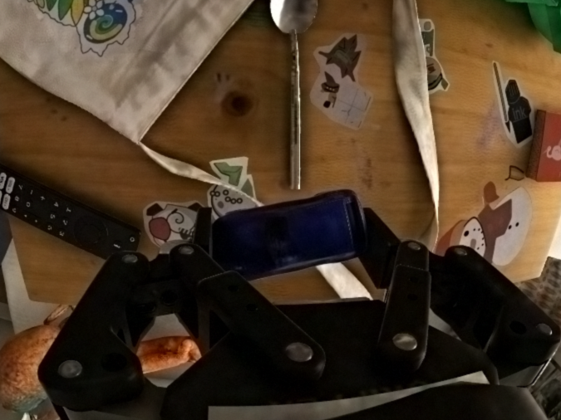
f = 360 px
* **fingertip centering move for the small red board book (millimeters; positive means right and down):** [308, -8]
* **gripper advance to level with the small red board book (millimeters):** 95
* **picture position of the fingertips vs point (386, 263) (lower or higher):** higher
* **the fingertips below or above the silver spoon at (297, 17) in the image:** below
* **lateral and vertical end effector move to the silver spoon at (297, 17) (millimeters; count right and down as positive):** [24, -103]
